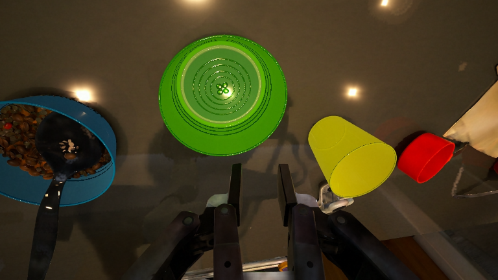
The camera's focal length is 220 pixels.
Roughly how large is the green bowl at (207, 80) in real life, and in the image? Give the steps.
True span ≈ 12.0 cm
Opposite edges: (158, 95), (287, 95)
Span in pixels = 287 - 158 = 129 px
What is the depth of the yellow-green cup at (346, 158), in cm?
24.7
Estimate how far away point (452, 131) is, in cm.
35.2
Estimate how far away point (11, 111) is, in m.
0.203
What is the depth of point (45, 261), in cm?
25.3
